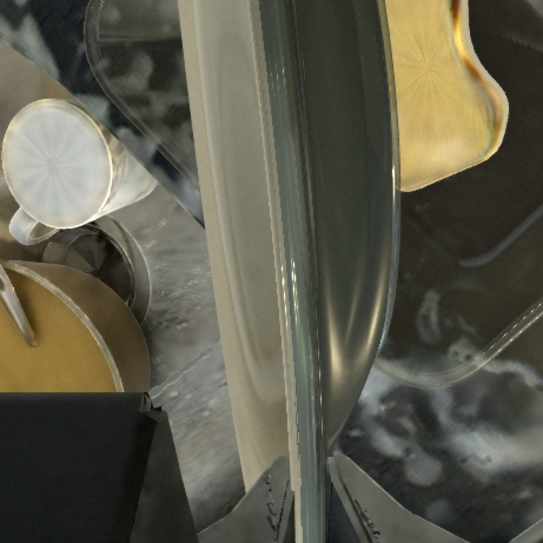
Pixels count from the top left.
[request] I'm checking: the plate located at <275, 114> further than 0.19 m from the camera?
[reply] no
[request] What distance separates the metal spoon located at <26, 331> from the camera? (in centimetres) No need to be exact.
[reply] 62 cm
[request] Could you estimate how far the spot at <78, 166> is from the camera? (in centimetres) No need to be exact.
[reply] 55 cm
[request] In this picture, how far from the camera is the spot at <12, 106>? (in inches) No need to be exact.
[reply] 25 in
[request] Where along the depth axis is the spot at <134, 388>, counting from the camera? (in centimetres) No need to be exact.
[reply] 61 cm
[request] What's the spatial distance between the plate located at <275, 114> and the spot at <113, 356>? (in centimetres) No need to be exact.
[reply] 51 cm
